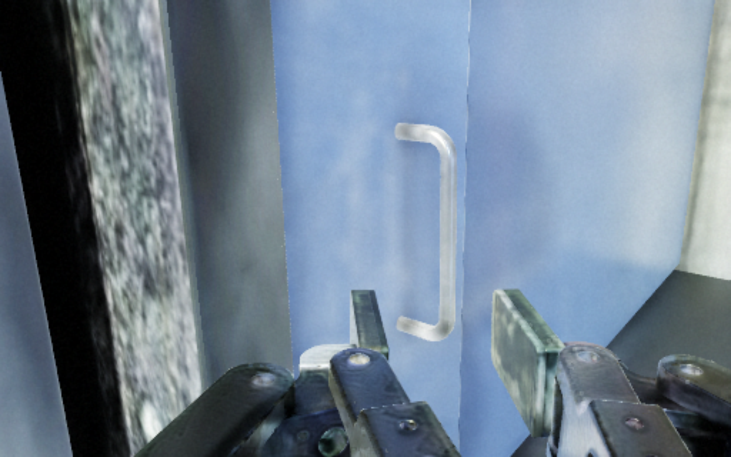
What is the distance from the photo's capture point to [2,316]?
0.215 meters

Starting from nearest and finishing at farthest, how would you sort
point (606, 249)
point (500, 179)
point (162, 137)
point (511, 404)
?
point (162, 137), point (500, 179), point (511, 404), point (606, 249)

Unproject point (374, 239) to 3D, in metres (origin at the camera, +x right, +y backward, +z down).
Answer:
(0.004, -0.296, 0.005)

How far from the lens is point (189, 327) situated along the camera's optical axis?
0.210 m

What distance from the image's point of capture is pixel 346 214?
0.904 ft

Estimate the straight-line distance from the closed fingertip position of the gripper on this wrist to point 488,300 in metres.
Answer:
0.247

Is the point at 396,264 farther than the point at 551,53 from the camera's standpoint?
No

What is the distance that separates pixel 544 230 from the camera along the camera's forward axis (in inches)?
18.25

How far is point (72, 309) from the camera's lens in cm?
27.0

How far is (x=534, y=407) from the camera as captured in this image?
0.447 ft

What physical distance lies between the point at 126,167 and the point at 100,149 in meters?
0.017

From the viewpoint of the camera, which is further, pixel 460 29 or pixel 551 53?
pixel 551 53

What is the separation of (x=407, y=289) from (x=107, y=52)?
0.188m

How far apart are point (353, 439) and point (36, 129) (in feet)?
0.694

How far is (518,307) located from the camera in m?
0.152

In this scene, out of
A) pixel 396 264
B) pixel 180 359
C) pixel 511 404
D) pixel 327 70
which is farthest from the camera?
pixel 511 404

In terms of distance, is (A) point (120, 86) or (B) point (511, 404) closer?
(A) point (120, 86)

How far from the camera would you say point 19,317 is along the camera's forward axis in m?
0.219

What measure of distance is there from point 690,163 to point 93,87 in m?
0.823

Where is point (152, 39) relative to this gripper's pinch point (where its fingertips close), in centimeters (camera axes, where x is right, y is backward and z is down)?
(-8.3, -1.4, -8.3)

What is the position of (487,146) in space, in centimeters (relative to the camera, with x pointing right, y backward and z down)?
(7.4, -37.0, -5.0)

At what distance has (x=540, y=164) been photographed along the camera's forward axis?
0.437 m

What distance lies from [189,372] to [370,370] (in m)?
0.121

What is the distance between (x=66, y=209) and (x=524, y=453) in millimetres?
401

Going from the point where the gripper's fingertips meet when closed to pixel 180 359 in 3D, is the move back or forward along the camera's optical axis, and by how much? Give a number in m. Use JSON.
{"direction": "forward", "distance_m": 0.049}

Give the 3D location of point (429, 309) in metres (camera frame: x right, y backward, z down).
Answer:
(0.036, -0.347, 0.046)

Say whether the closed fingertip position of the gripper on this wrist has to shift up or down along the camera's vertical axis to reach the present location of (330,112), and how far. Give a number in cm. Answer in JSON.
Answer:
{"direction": "up", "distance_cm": 7.5}
